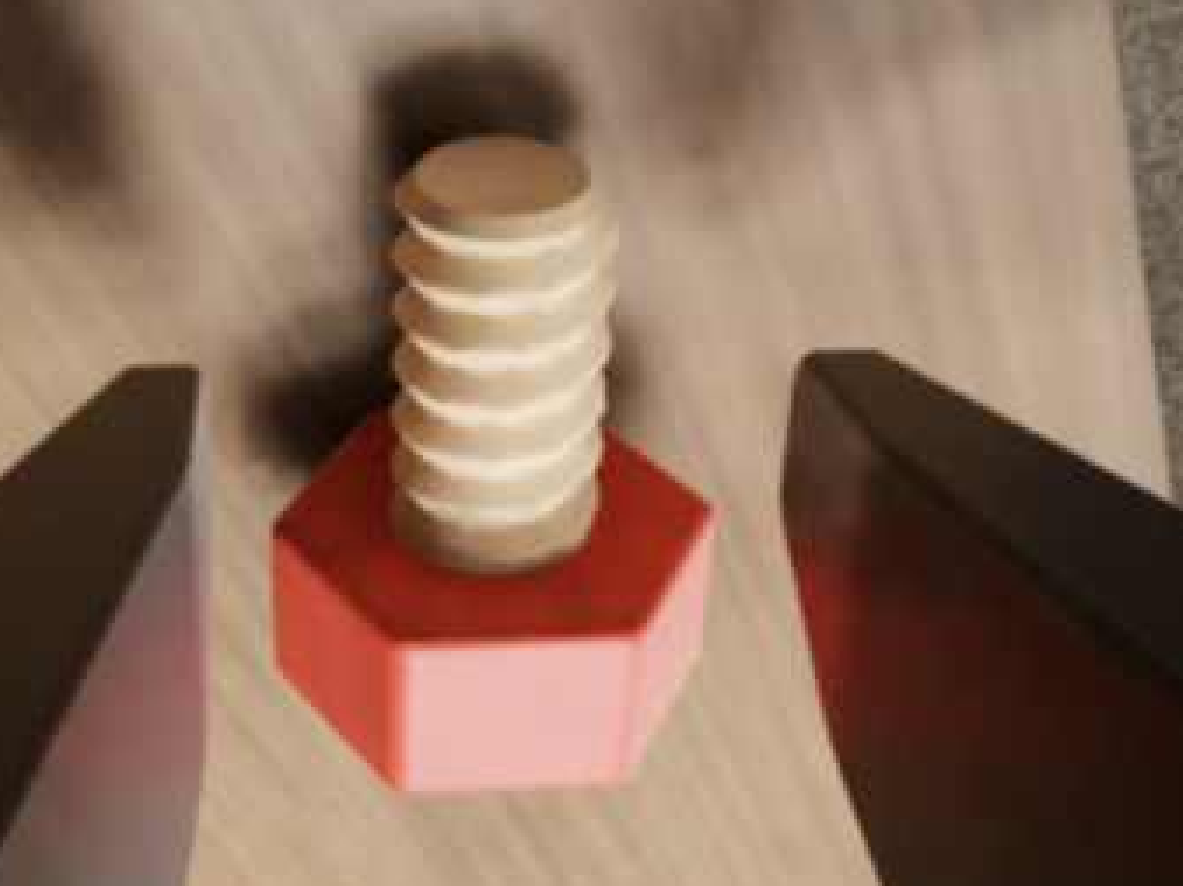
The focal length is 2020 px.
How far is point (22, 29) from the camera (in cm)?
10.9
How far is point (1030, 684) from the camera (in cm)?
8.0
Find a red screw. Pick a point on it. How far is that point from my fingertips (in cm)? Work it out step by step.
Where the fingertips would meet: pixel (495, 448), depth ≈ 11.1 cm
Red screw: pixel (495, 649), depth ≈ 11.4 cm
Forward = object depth - fingertip depth = 11.4 - 11.1 = 0.3 cm
Right of the fingertips ≈ 0.0 cm
Down from the fingertips ≈ 1.1 cm
Total distance = √(forward² + right² + down²) = √(0.3² + 0.0² + 1.1²) = 1.1 cm
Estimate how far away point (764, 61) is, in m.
0.113
